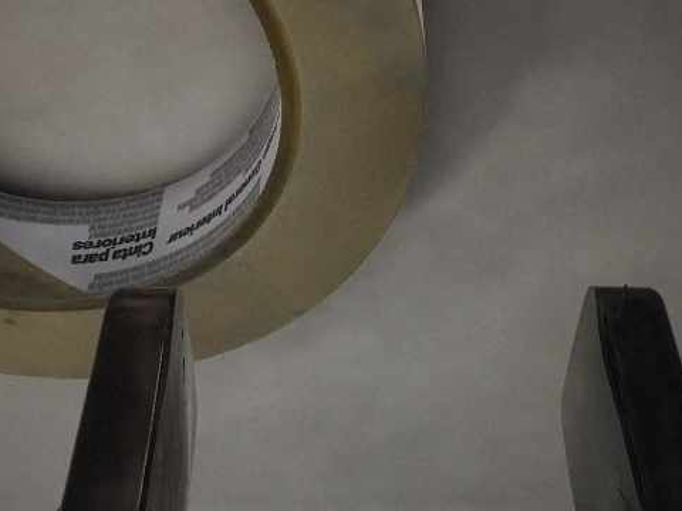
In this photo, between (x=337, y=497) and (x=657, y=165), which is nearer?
(x=657, y=165)

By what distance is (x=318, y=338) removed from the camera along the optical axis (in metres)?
0.21

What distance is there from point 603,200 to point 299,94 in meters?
0.07

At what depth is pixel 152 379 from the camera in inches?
3.72

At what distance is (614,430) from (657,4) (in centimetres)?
8.6

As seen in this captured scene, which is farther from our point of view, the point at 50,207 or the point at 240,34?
the point at 50,207

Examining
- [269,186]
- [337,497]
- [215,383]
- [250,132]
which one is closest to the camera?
[269,186]

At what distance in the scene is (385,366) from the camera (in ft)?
0.71

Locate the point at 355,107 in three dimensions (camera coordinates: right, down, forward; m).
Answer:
(0.002, -0.020, 0.140)

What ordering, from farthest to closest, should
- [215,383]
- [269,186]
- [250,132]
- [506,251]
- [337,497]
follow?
[337,497], [215,383], [506,251], [250,132], [269,186]

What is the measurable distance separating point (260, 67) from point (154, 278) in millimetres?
37

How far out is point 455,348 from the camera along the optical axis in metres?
0.21

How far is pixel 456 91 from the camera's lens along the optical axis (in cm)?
16.9

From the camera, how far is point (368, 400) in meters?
0.23

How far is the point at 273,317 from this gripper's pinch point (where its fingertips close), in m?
0.06

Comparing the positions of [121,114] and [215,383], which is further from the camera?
[215,383]

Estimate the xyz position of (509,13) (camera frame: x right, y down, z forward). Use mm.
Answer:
(25, -36, 158)

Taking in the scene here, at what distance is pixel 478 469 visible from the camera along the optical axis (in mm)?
244

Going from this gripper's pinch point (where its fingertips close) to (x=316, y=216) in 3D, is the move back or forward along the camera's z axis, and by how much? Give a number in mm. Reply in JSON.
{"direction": "forward", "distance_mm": 41}

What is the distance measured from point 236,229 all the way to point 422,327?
0.06 meters

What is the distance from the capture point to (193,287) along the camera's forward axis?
0.16 m

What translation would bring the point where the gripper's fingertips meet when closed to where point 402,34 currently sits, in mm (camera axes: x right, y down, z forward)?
(4, -36, 19)

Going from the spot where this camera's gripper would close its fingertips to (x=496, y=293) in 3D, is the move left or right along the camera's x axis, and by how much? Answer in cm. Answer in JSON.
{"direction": "right", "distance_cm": 2.6}

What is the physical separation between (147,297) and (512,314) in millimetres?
117

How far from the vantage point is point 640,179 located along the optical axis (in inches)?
7.14

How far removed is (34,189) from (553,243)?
0.09 metres

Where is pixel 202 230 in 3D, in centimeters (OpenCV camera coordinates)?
(-2.2, -0.4, 16.5)
